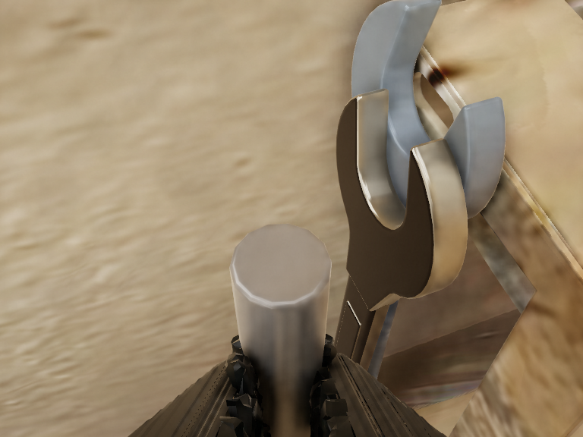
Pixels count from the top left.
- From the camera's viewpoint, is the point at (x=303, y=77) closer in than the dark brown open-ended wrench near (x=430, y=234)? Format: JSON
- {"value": false}
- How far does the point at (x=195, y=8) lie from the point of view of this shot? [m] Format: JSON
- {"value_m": 0.097}
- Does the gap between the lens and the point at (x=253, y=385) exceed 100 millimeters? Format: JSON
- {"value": false}
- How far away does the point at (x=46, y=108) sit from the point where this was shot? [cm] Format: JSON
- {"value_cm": 10.1}
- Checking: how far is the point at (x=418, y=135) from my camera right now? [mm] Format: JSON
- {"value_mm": 105}
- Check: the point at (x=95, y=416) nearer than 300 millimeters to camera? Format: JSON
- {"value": true}
